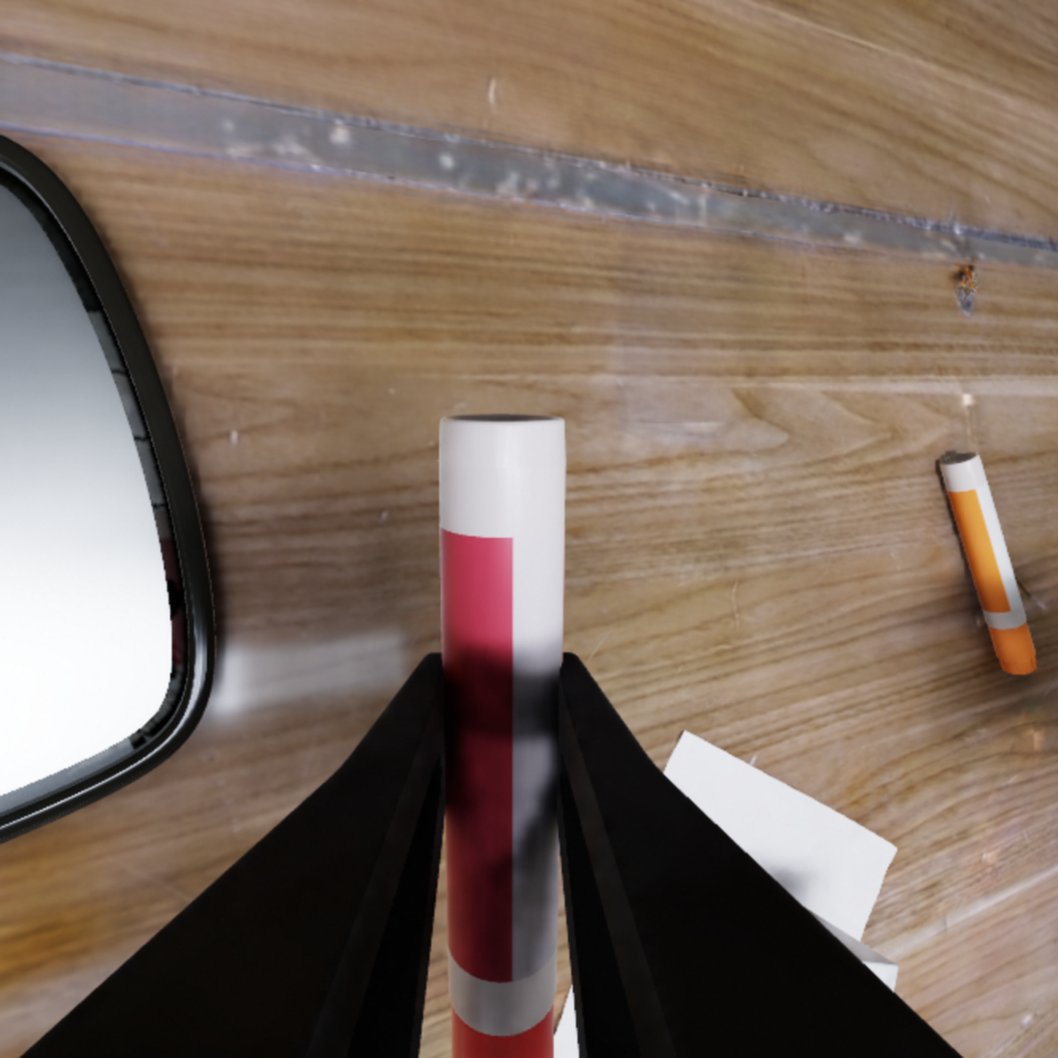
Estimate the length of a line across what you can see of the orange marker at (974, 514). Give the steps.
True size ≈ 9.6 cm
Endpoints: (957, 453), (1007, 628)
Apparent size = √((1007 - 957)² + (628 - 453)²) = 182 px
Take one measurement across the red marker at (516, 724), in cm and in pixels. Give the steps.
True size ≈ 1.7 cm
Endpoints: (444, 724), (558, 724)
Apparent size = 558 - 444 = 114 px
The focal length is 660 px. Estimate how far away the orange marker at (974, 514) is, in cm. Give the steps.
Depth = focal length · true size / apparent size = 660 · 9.6 / 182 = 34.8 cm
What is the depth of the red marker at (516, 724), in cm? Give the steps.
Depth = focal length · true size / apparent size = 660 · 1.7 / 114 = 9.8 cm
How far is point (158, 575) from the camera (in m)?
0.191
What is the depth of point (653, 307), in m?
0.275
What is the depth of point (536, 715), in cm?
9.4
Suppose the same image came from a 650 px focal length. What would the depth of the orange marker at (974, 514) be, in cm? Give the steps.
Depth = focal length · true size / apparent size = 650 · 9.6 / 182 = 34.3 cm
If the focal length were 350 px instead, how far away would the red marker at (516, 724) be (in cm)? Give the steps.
Depth = focal length · true size / apparent size = 350 · 1.7 / 114 = 5.2 cm
